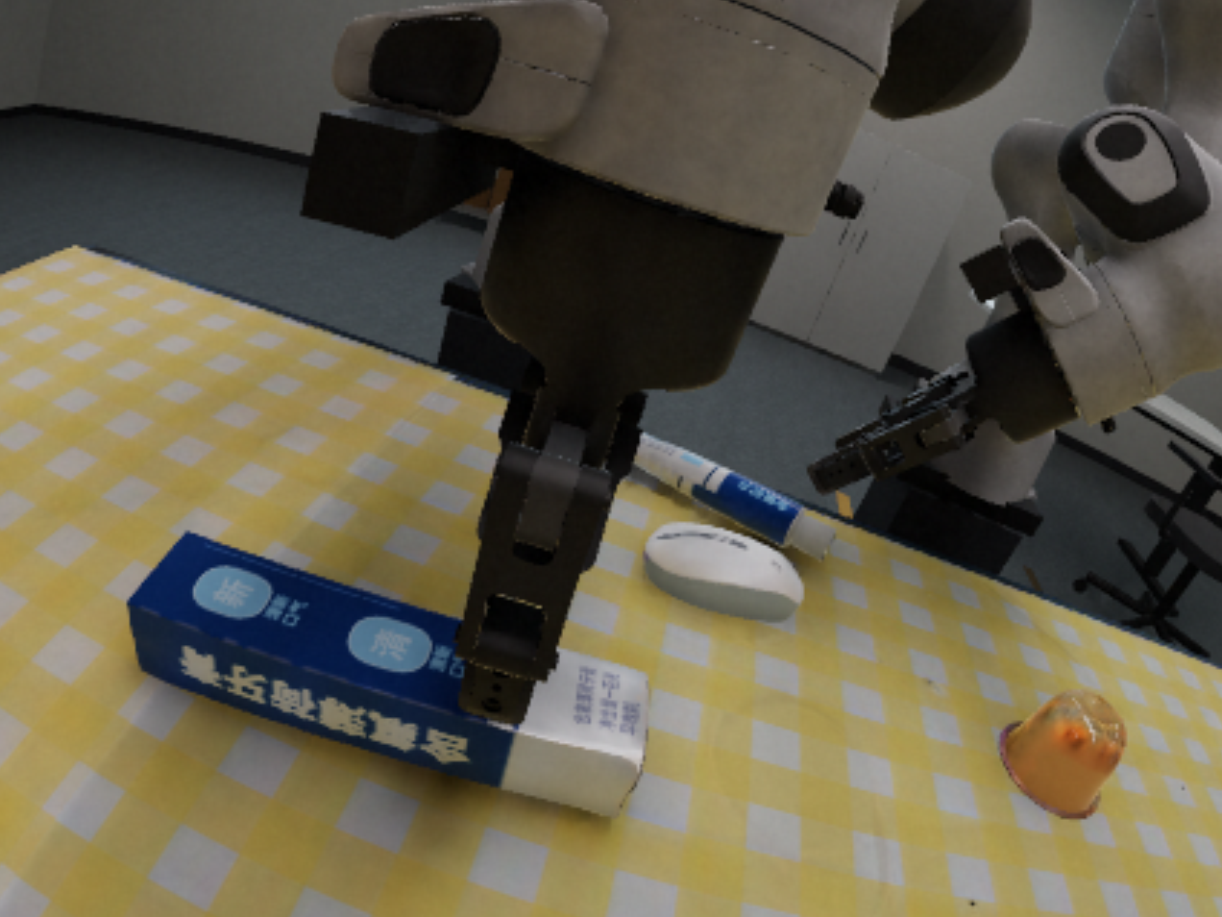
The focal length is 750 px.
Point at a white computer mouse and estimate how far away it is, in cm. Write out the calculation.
Position in the image: (724, 557)
Opposite edges: (646, 546), (803, 599)
Size in the image = sqrt((803 - 646)**2 + (599 - 546)**2) = 166 px
True size ~ 10.2 cm
Distance = focal length * true size / size in the image = 750 * 10.2 / 166 = 46.1 cm
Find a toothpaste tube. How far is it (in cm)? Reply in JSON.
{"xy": [696, 471], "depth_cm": 52.5}
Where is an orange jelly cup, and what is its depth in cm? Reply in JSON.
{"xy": [1087, 742], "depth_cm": 38.6}
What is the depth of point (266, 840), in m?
0.224
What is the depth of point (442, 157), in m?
0.158
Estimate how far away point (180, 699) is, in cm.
25.2
